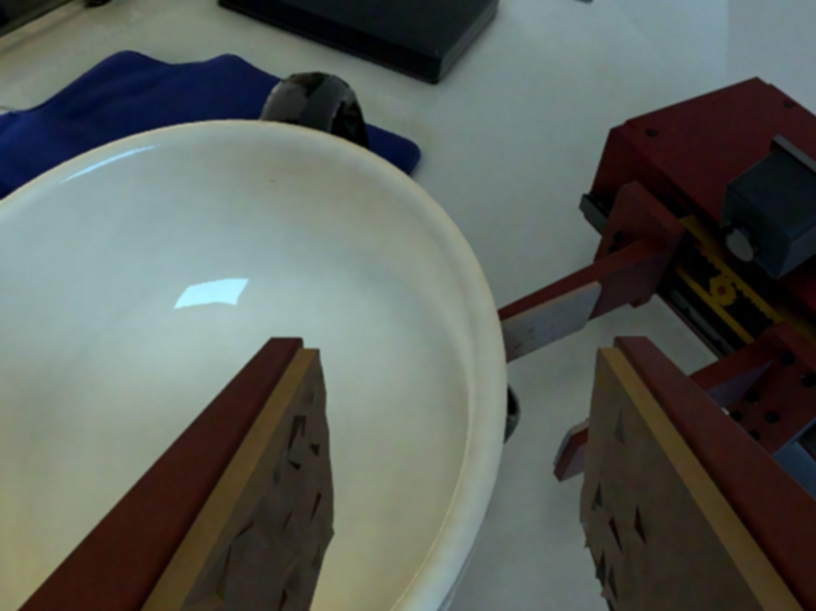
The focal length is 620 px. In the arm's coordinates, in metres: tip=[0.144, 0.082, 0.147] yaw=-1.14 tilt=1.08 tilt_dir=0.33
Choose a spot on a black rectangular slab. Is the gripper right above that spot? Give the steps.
Black rectangular slab: at (417, 28)
Spot straight below the gripper: (396, 589)
Offset right in the picture: about 0.001 m
Offset up in the picture: about 0.337 m
Picture right, in the arm's axes = (cos(yaw), sin(yaw)) = (cos(-1.14), sin(-1.14)) = (0.418, -0.909)
Picture up, in the arm's axes = (-sin(yaw), cos(yaw)) = (0.909, 0.418)
Move = offset right * picture right + offset up * picture up = 0.001 * (0.418, -0.909) + 0.337 * (0.909, 0.418) = (0.307, 0.140) m
Goal = tip + move = (0.144, 0.082) + (0.307, 0.140) = (0.451, 0.222) m
Length of the move = sqrt(0.307^2 + 0.140^2) = 0.337 m
Lined up (within 0.02 m)? 0.337 >= 0.02, so no
